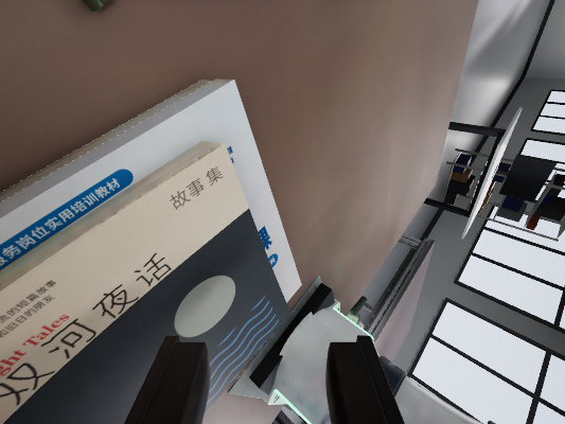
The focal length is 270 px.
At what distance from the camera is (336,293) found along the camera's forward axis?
1.716 ft

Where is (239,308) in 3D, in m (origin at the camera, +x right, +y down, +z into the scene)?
(-0.035, 0.079, 0.216)

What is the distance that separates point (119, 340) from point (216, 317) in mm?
69

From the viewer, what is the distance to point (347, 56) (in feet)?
0.93

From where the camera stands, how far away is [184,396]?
7.7 cm

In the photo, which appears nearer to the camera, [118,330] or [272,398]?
[118,330]

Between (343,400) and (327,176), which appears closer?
(343,400)

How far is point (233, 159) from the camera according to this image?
174 millimetres

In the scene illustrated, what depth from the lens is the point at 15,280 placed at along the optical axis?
10.0 centimetres

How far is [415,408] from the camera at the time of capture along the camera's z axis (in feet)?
1.01

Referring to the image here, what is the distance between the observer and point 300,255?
14.32 inches

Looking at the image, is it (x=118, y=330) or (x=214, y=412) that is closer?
(x=118, y=330)

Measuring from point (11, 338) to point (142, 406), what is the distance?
75mm

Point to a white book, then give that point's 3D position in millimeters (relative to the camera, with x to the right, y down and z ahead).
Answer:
(27, 212), at (-103, 0, 106)

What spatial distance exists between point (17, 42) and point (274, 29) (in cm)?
15.5

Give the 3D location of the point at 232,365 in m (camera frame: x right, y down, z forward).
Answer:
(-0.045, 0.139, 0.242)

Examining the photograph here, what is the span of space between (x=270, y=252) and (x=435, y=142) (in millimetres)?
618

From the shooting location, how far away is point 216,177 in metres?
0.15
